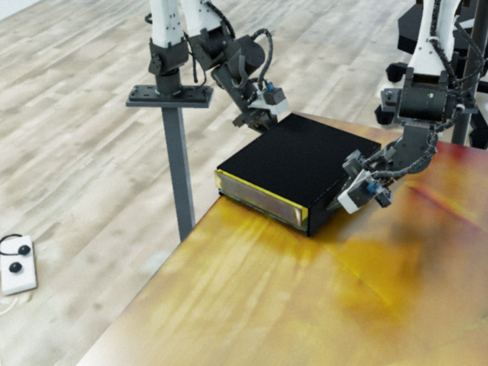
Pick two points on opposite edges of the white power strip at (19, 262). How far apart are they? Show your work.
True span: about 11.1 cm
Edges: (1, 265), (33, 260)
Span in the image = sqrt((33 - 1)^2 + (265 - 260)^2) = 32 px
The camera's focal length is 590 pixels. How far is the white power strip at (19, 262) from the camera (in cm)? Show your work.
Depth = focal length * true span / span in the image = 590 * 11.1 / 32 = 204.7 cm
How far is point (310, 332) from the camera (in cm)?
87.5
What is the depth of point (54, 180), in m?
2.511
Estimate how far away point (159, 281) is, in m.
0.978
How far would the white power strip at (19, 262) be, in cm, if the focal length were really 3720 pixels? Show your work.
Depth = focal length * true span / span in the image = 3720 * 11.1 / 32 = 1290.4 cm
